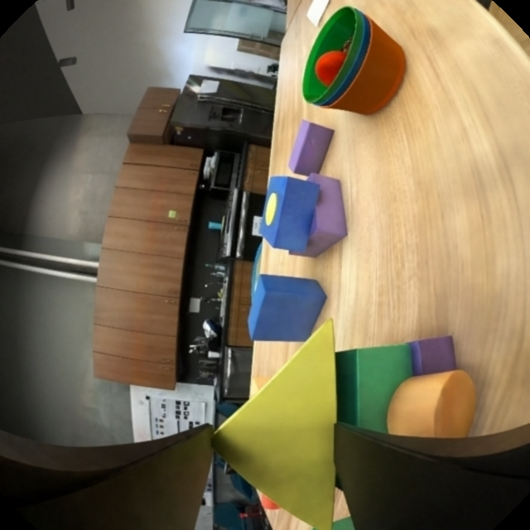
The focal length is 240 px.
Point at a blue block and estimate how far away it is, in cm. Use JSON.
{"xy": [301, 196], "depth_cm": 23.3}
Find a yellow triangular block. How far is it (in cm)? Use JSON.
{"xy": [279, 415], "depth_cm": 7.9}
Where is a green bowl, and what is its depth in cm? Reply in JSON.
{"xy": [330, 41], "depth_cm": 18.6}
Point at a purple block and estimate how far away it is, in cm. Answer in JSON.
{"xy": [330, 224], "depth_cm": 23.9}
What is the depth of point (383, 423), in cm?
8.4
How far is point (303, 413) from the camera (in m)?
0.079
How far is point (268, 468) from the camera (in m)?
0.069
